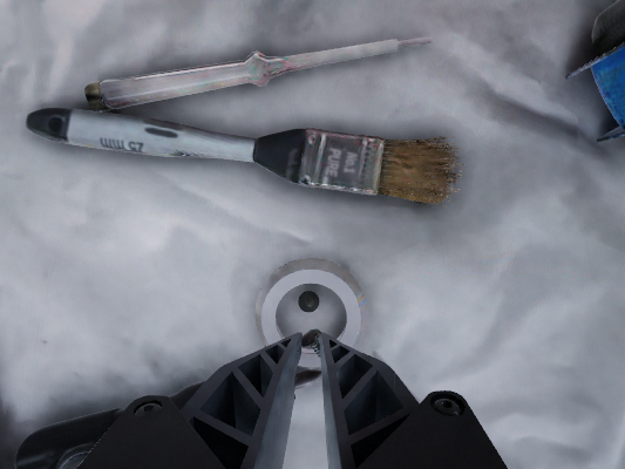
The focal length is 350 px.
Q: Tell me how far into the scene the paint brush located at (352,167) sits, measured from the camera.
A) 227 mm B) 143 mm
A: B
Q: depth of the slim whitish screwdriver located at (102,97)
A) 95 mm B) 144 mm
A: B
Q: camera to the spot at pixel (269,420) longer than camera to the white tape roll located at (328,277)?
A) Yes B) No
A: B
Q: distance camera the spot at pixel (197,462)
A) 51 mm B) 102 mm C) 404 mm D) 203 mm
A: A
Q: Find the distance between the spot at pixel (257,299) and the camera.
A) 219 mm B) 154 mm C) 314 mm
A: B
